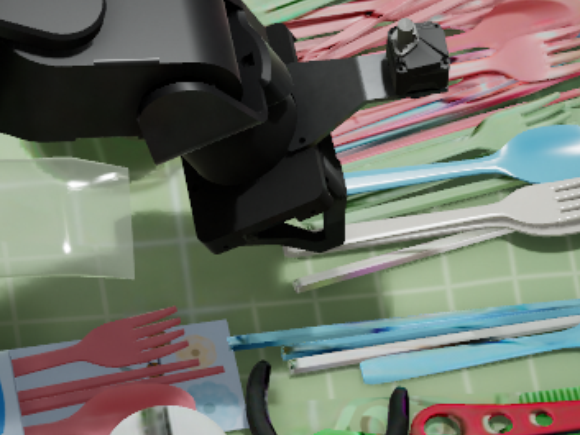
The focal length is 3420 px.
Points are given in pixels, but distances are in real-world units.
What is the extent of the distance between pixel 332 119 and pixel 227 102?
0.081 m

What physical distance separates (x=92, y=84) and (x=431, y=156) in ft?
0.909

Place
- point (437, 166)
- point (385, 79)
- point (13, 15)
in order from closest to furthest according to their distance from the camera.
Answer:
point (13, 15)
point (385, 79)
point (437, 166)

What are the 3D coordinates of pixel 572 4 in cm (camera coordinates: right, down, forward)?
(14.6, -11.1, 177.3)

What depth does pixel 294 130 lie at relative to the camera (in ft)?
5.203

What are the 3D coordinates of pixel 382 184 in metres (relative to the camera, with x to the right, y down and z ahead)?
(0.046, -0.016, 1.710)

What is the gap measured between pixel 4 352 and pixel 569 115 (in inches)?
12.48

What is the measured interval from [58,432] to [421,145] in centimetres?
24.8

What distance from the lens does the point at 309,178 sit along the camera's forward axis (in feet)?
5.158

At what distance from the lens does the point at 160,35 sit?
150.2cm

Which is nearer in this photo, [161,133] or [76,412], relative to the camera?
[161,133]

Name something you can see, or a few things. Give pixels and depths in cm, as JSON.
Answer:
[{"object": "blue spoon", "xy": [557, 146], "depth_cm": 172.9}]

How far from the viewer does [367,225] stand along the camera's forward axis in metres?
1.700

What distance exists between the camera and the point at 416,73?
1.564 metres

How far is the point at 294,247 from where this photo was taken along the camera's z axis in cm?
165.9

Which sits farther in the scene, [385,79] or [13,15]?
[385,79]

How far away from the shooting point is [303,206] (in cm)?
156.9

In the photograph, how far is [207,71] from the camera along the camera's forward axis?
150.5 centimetres
